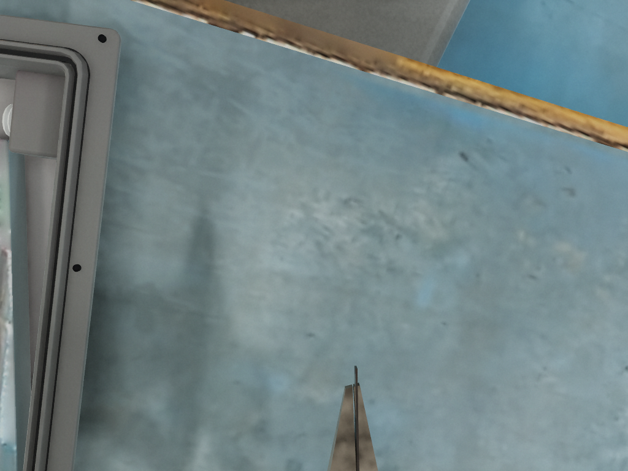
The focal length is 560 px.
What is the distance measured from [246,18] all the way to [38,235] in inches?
4.57

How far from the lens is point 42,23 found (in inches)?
6.77

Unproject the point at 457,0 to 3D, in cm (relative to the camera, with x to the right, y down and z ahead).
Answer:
(19.8, -32.6, 77.7)

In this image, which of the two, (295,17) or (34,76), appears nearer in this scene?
(34,76)

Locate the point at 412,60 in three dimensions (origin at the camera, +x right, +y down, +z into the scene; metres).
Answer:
(0.042, -0.074, 0.238)

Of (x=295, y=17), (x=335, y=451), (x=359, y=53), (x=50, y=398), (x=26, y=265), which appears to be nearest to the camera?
(x=335, y=451)

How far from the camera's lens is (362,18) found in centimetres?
75.5

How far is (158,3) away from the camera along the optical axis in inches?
8.66

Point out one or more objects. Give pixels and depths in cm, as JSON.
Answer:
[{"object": "grey enclosure", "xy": [38, 74], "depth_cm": 18.3}, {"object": "red handled pliers", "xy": [356, 446], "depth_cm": 15.5}]

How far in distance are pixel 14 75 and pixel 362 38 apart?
0.624m

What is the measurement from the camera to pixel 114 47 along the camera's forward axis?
172 mm

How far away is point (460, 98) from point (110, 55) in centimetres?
14.5

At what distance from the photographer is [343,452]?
15.5 cm

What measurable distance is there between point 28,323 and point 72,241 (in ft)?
0.174

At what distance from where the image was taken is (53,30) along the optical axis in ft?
0.564

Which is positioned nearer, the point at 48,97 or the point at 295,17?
the point at 48,97

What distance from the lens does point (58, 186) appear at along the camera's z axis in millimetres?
171

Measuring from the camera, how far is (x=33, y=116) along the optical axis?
0.183 m
